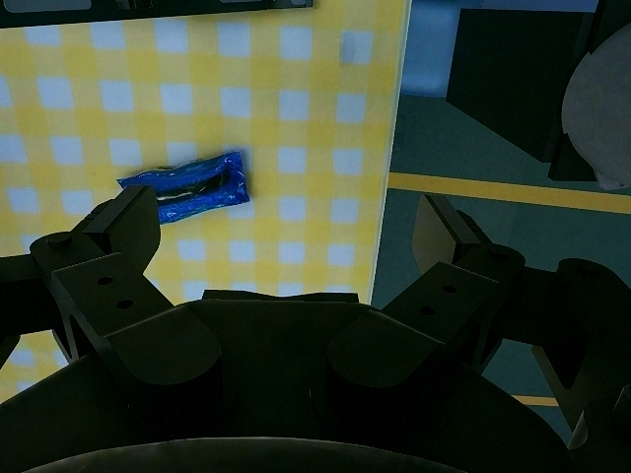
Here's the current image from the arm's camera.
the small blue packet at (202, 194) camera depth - 42.2 cm
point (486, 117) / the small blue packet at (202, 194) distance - 39.7 cm
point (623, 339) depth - 7.9 cm
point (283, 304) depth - 8.5 cm
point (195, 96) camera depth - 41.5 cm
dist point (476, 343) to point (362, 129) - 37.1 cm
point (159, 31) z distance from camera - 38.8 cm
